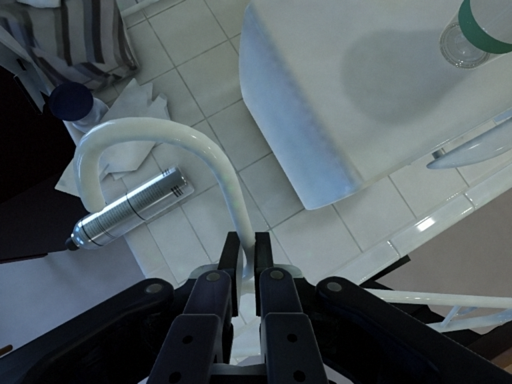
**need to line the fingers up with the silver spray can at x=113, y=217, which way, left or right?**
left

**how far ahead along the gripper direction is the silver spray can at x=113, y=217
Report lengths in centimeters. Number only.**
22.7

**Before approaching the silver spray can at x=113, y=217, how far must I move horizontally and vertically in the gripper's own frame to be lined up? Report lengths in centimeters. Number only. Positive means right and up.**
(-20.5, -7.5)

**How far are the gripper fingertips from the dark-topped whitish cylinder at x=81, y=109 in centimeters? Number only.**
37.9

